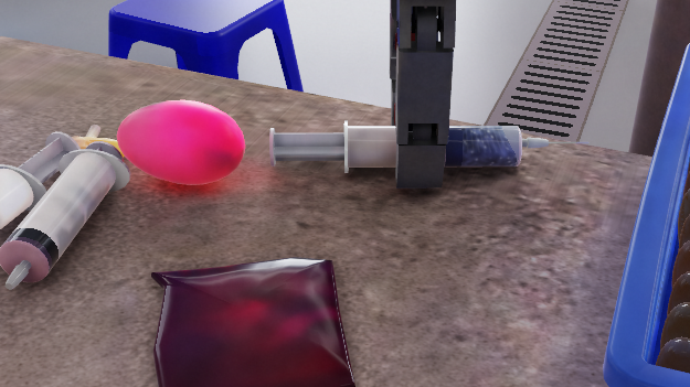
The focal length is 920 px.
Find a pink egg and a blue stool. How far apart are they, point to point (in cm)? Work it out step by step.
Pink egg: pixel (212, 151), depth ≈ 65.8 cm
Blue stool: pixel (201, 43), depth ≈ 168.6 cm
Offset across the image ≈ 38.1 cm
Depth offset = 168.6 − 65.8 = 102.8 cm
Straight-line distance = √(offset across the image² + depth offset²) = √(38.1² + 102.8²) = 109.6 cm
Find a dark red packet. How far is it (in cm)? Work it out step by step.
Pixel: (275, 312)
Opposite edges: (153, 352), (344, 330)
Size in pixels = √((344 − 153)² + (352 − 330)²) = 192 px
Physical size ≈ 11.2 cm
Depth = focal length × physical size ÷ size in pixels = 920 × 11.2 ÷ 192 = 53.7 cm
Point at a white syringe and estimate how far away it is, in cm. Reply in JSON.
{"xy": [378, 148], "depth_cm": 70.1}
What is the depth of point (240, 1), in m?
1.819
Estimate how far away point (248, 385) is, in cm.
51.1
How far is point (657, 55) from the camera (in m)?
1.053
